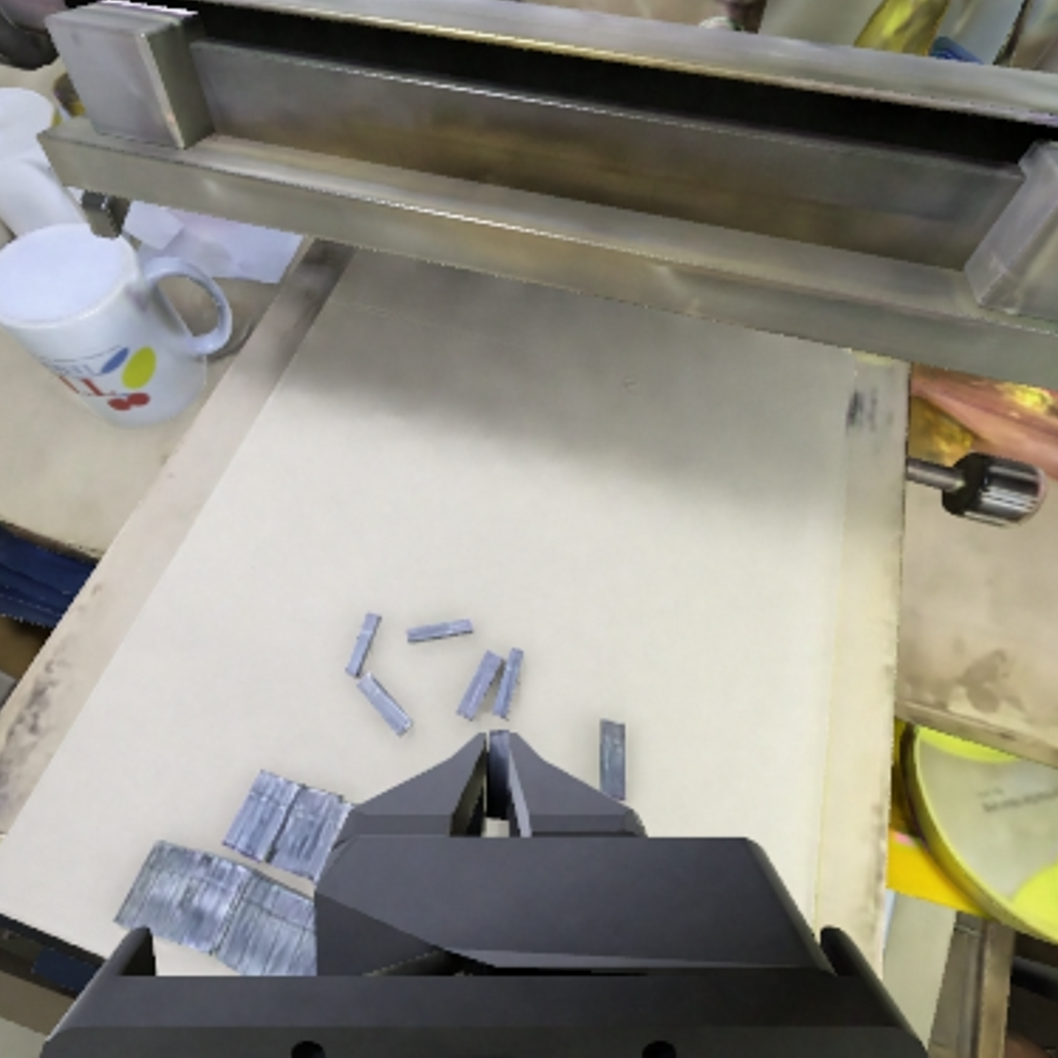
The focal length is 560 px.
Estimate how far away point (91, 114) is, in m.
0.135
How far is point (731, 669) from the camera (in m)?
0.208
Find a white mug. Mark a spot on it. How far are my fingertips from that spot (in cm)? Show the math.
Where the fingertips would meet: at (497, 752), depth ~ 17.0 cm
White mug: at (89, 338), depth ~ 32.1 cm
Ahead = object depth - fingertip depth = 32.1 - 17.0 = 15.1 cm
Right of the fingertips ~ -23.5 cm
Down from the fingertips ~ -17.2 cm
Total distance = sqrt(ahead**2 + right**2 + down**2) = sqrt(15.1**2 + (-23.5)**2 + (-17.2)**2) = 32.8 cm
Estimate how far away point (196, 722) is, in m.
0.201
